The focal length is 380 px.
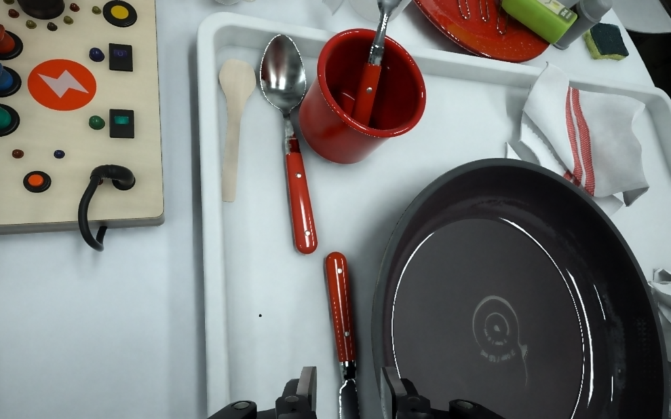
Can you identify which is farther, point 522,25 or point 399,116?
point 522,25

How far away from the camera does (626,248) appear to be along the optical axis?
15.16 inches

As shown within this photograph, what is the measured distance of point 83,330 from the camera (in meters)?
0.258

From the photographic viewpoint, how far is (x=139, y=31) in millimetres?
296

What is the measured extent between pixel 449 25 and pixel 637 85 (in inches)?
11.88

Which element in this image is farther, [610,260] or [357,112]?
[610,260]

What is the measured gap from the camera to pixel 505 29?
49.6 centimetres

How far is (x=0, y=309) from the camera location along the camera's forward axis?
0.245 meters

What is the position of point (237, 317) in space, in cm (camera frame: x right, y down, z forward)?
(-7.4, 8.2, 29.0)

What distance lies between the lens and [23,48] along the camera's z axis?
263 mm

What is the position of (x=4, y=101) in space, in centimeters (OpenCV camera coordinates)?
(-21.6, -7.1, 25.1)

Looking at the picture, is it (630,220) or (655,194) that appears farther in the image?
(655,194)

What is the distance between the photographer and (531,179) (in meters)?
0.376

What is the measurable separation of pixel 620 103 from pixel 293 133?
1.320 feet

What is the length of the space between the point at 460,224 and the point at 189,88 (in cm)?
28.2

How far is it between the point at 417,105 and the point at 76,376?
12.14 inches

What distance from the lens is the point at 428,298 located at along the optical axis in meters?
0.349
